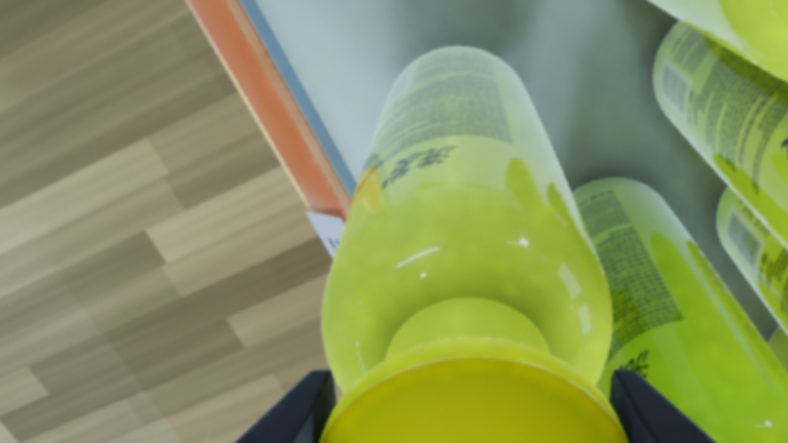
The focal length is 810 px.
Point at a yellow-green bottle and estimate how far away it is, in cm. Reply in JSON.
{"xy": [502, 220], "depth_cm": 12.5}
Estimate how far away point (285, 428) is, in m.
0.091
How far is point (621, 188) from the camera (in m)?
0.293
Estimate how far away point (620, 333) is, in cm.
21.3
